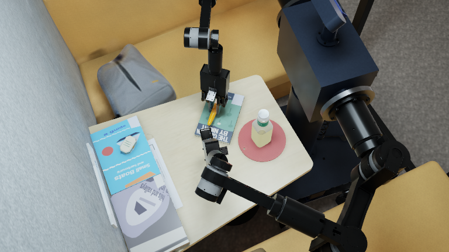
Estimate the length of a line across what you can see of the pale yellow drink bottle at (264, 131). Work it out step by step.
Actual size ~ 7.6 cm
Edges: (251, 131), (272, 131)
Size in the image = 272 - 251 = 21 px
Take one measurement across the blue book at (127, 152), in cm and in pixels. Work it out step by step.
Actual size ~ 18.6 cm
Edges: (100, 165), (148, 144)
Size in the image = sqrt((148 - 100)**2 + (165 - 144)**2) = 52 px
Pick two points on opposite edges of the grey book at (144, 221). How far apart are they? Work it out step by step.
Actual size ~ 19.0 cm
Edges: (122, 231), (175, 208)
Size in the image = sqrt((175 - 122)**2 + (231 - 208)**2) = 58 px
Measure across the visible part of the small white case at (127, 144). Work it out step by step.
Actual size ~ 6.7 cm
Edges: (123, 152), (133, 137)
Size in the image = sqrt((133 - 123)**2 + (152 - 137)**2) = 18 px
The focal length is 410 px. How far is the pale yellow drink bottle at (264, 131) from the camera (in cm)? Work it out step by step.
Distance from the camera = focal length * actual size / size in the image = 410 * 7.6 / 21 = 148.4 cm
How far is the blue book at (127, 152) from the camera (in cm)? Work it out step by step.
Distance from the camera = focal length * actual size / size in the image = 410 * 18.6 / 52 = 146.7 cm
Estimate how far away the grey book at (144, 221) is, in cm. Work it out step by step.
Distance from the camera = focal length * actual size / size in the image = 410 * 19.0 / 58 = 134.3 cm
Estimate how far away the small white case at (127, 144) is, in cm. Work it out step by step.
Distance from the camera = focal length * actual size / size in the image = 410 * 6.7 / 18 = 152.6 cm
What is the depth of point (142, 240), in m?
1.36
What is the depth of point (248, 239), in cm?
207.6
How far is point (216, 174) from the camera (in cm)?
99.6
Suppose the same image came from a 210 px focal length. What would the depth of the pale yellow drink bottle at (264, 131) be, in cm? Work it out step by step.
Distance from the camera = focal length * actual size / size in the image = 210 * 7.6 / 21 = 76.0 cm
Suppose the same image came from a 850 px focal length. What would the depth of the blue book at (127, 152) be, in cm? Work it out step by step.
Distance from the camera = focal length * actual size / size in the image = 850 * 18.6 / 52 = 304.0 cm
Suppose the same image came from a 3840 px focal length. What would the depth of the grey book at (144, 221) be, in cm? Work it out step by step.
Distance from the camera = focal length * actual size / size in the image = 3840 * 19.0 / 58 = 1257.9 cm
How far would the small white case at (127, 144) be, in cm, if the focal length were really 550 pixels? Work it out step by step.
Distance from the camera = focal length * actual size / size in the image = 550 * 6.7 / 18 = 204.7 cm
